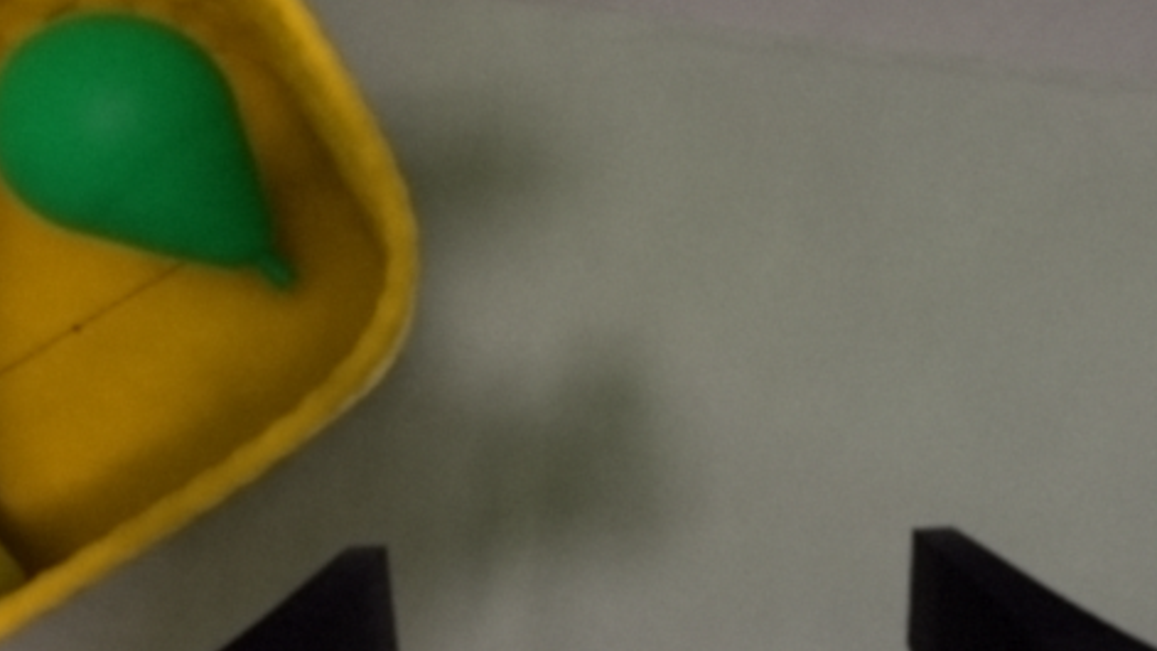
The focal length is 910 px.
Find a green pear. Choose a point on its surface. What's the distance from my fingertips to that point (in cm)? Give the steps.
Where the fingertips would meet: pixel (649, 594), depth ≈ 13.9 cm
Green pear: pixel (67, 111), depth ≈ 23.2 cm
Ahead = object depth - fingertip depth = 23.2 - 13.9 = 9.3 cm
Right of the fingertips ≈ -14.3 cm
Down from the fingertips ≈ -9.1 cm
Distance = sqrt(ahead^2 + right^2 + down^2) = sqrt(9.3^2 + (-14.3)^2 + (-9.1)^2) = 19.3 cm
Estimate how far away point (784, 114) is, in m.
0.306
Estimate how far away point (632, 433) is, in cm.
28.2
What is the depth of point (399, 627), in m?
0.270
